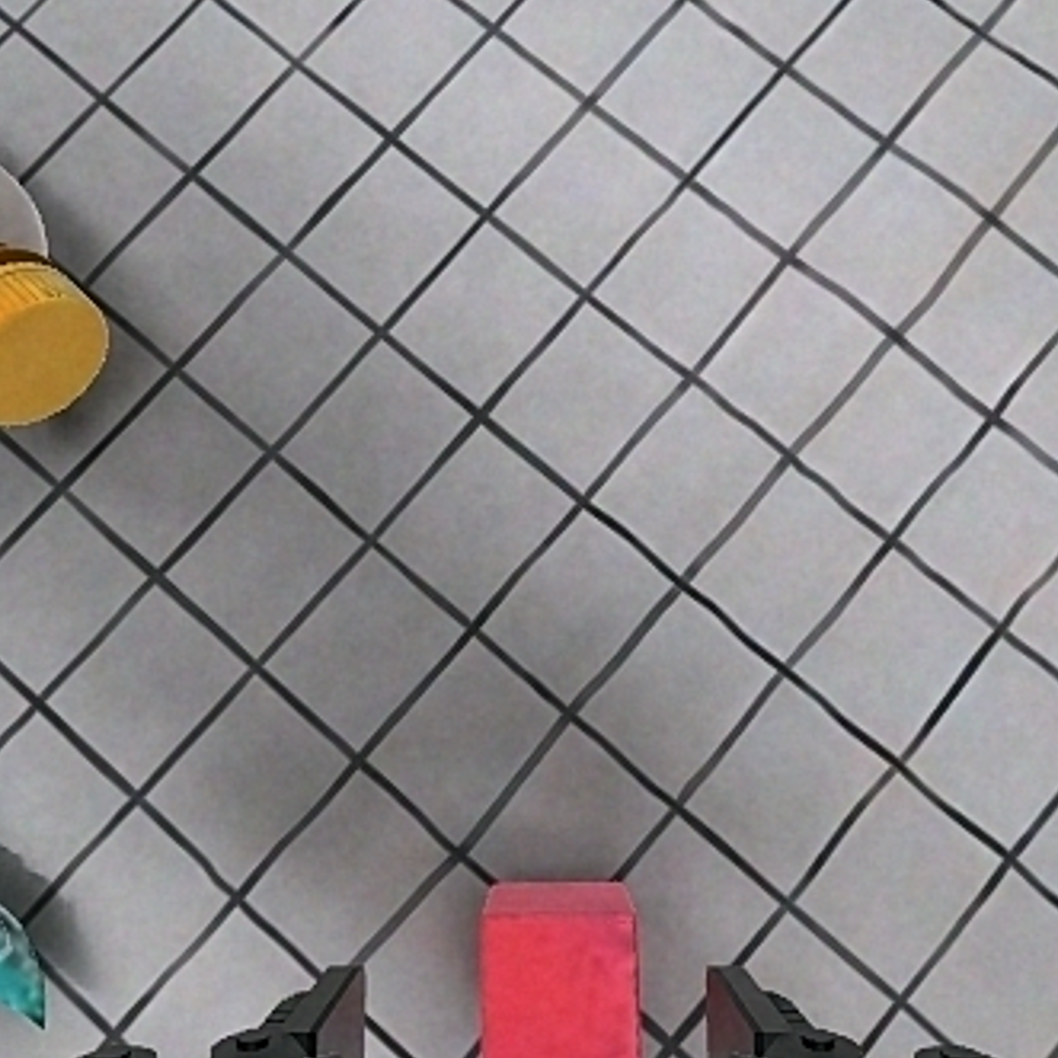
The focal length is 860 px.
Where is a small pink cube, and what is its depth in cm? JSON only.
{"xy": [573, 960], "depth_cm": 19.2}
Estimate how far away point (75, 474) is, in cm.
24.6
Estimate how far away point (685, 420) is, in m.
0.246
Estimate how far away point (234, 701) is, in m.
0.237
